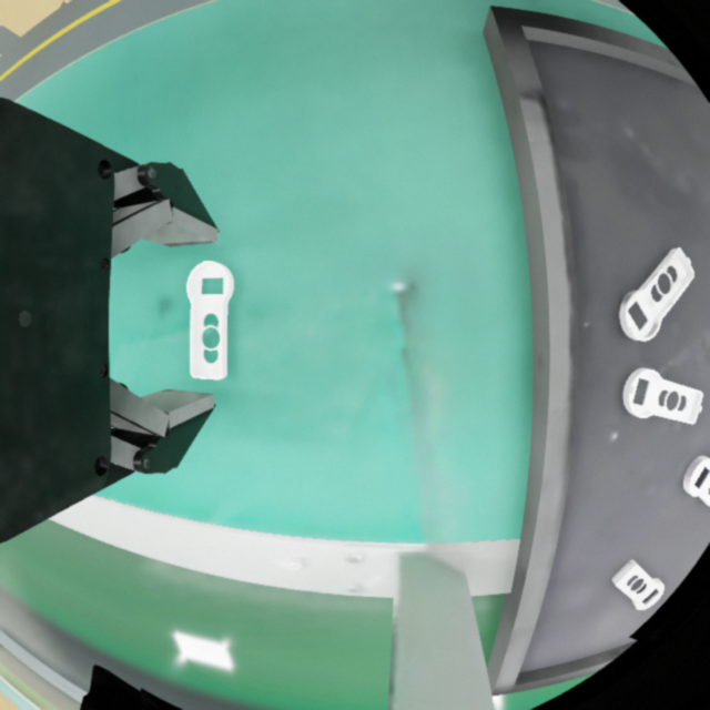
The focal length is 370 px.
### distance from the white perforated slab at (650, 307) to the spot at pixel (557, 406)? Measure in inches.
2.9 in

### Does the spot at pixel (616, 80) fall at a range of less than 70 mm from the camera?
No

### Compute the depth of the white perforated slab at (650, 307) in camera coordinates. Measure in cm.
13.9 cm

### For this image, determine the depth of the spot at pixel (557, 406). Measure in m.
0.140 m

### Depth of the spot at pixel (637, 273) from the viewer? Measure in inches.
5.5 in

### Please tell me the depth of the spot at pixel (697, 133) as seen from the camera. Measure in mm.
122 mm

